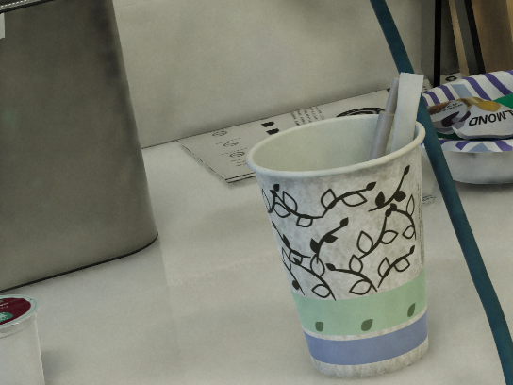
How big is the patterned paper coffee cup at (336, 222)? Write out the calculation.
True size: about 13.3 cm
Edges: (335, 118), (339, 376)
Apparent size = sqrt((339 - 335)^2 + (376 - 118)^2) = 258 px
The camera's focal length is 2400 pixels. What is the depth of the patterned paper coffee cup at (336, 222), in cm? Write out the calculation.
Depth = focal length * true size / apparent size = 2400 * 13.3 / 258 = 123.7 cm
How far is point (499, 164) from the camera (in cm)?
142.1
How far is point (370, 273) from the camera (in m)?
1.166
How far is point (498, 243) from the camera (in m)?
1.343
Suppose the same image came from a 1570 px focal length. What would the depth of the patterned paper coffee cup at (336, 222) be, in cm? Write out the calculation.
Depth = focal length * true size / apparent size = 1570 * 13.3 / 258 = 80.9 cm
